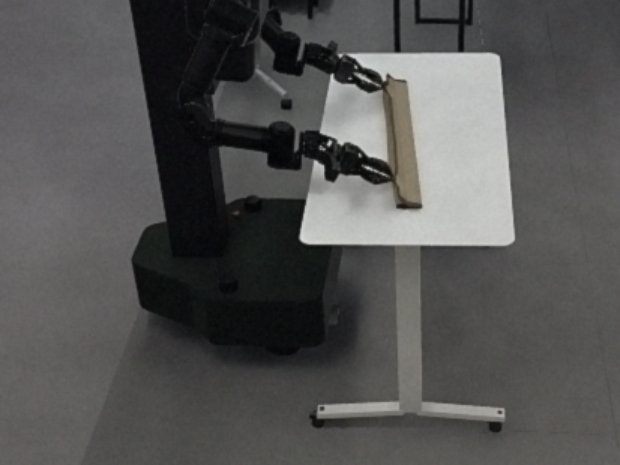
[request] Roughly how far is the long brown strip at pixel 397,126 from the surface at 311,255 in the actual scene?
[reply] 0.57 m
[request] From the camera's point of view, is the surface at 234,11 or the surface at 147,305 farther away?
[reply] the surface at 147,305
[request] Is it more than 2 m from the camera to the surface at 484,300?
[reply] yep
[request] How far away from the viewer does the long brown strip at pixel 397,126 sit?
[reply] 3.54 m
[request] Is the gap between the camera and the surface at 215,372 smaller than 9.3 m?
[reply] yep
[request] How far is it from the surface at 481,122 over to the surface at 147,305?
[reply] 1.33 m
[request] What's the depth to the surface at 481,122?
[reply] 3.58 m
